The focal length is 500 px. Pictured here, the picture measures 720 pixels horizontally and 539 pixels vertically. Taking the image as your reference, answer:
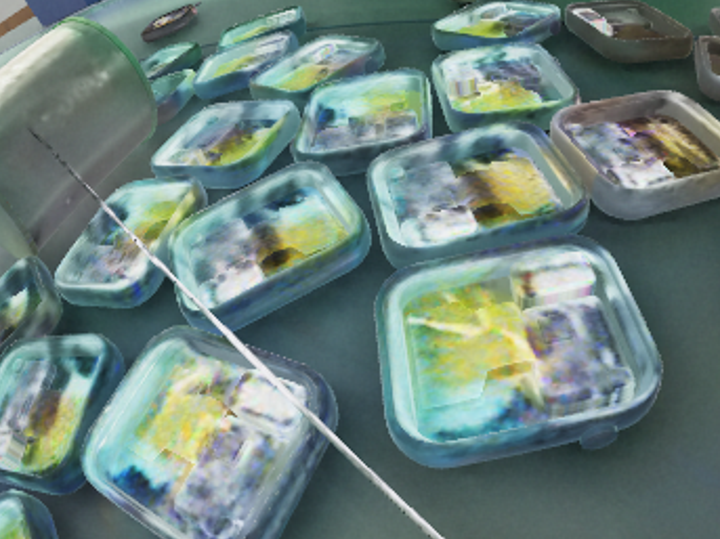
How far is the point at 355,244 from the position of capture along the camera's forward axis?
0.100 meters

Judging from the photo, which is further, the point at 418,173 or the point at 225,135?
the point at 225,135

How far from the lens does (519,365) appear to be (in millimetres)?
77

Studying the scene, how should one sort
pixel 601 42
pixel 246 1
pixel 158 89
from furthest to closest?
pixel 246 1 > pixel 158 89 > pixel 601 42

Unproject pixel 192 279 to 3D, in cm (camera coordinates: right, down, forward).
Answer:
(-3.7, 0.2, 10.6)

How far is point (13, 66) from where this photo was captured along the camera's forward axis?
0.127 meters

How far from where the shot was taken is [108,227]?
0.140m

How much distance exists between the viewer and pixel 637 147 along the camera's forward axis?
4.06 inches

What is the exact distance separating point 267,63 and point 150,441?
14.8 centimetres

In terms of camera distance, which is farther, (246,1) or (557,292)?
(246,1)

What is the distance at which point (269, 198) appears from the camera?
4.90 inches

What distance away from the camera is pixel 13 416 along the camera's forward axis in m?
0.094

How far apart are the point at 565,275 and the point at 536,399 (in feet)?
0.074

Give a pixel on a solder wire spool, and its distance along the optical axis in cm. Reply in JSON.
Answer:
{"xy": [91, 114], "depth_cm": 13.9}

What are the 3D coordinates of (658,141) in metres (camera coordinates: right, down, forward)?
(0.069, -0.031, 0.101)

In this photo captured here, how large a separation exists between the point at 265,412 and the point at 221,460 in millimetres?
11

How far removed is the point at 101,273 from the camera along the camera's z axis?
0.399 feet

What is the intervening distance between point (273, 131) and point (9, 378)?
0.099 metres
